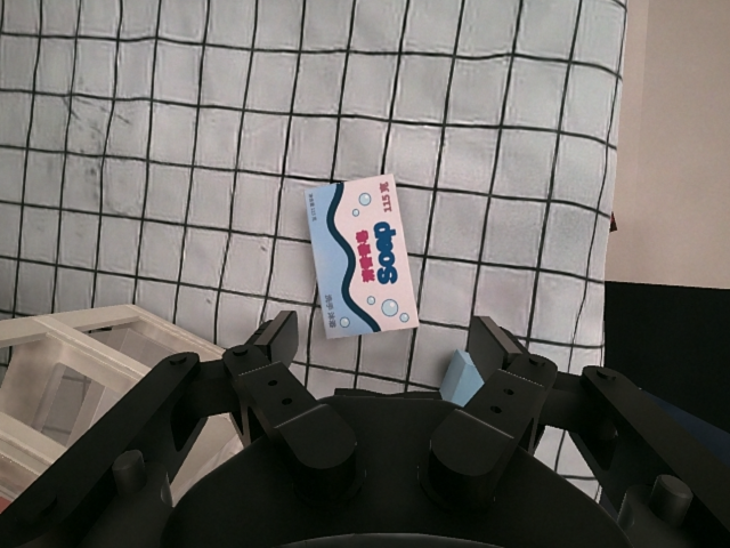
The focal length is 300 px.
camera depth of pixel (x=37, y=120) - 25.4cm
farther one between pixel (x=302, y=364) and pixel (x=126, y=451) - pixel (x=302, y=364)
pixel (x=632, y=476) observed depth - 7.2cm
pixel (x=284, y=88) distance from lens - 22.8cm
